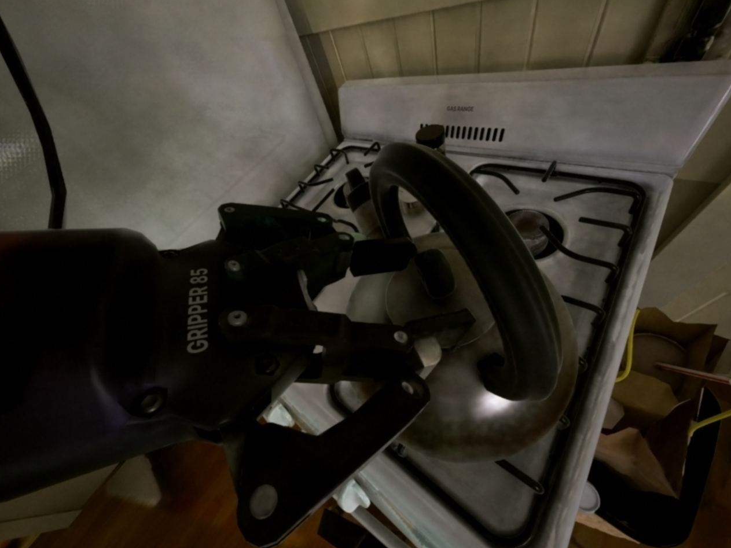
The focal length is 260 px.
Query: What's the z-distance of the kettle seen at column 521, row 357 from the camera?
Result: 84 millimeters.
Query: Can you tell how far the stove grate seen at column 591, row 356 is from the camera?
Result: 258 millimeters.
Query: Estimate how far from the lens the point at column 155, row 271 is.
Result: 93 millimeters.
Query: Does the camera see the point at column 513, row 524 from a shorter distance than the point at column 20, row 260?
Result: No.
Query: Give me the range from the camera to the point at column 498, row 339.
Result: 148 millimeters.
Query: farther from camera: the point at column 307, row 349 or the point at column 479, row 323?
Result: The point at column 479, row 323.
Query: distance camera the point at column 406, row 280
Result: 178 millimeters.
